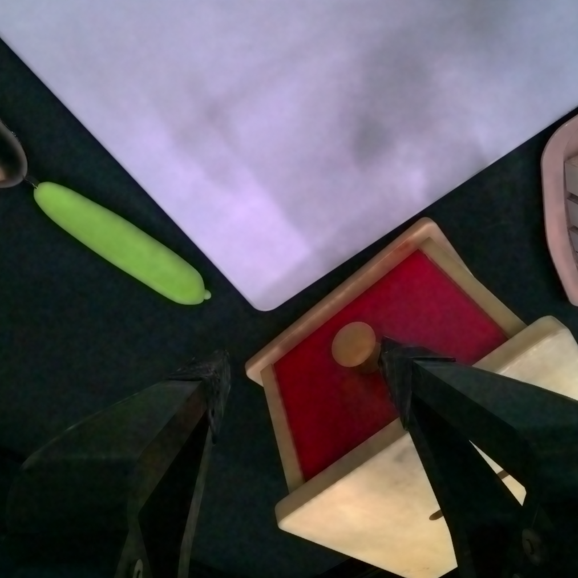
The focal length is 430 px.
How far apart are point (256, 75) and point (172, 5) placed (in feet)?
0.132

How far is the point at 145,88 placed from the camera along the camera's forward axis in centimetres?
17.7

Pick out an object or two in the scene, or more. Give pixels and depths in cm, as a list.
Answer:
- pink tray (553, 199): 24.7 cm

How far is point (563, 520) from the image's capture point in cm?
6.6

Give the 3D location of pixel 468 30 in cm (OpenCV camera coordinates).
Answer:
(8.1, -11.7, 19.2)

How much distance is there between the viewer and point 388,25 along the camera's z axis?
18.4 cm

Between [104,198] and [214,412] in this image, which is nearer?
[214,412]

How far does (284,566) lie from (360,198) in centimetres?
41.6

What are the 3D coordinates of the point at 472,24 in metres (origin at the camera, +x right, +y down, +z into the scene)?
(0.083, -0.119, 0.191)

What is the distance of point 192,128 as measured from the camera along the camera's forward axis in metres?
0.190

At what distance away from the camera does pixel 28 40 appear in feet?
0.526

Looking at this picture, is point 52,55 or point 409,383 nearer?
point 409,383

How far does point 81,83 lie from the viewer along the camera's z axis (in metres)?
0.172

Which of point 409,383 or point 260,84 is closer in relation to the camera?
point 409,383

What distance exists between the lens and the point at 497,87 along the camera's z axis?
21.0 centimetres

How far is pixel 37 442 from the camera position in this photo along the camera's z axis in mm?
281

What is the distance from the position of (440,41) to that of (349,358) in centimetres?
15.1

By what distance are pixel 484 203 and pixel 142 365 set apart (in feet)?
0.754
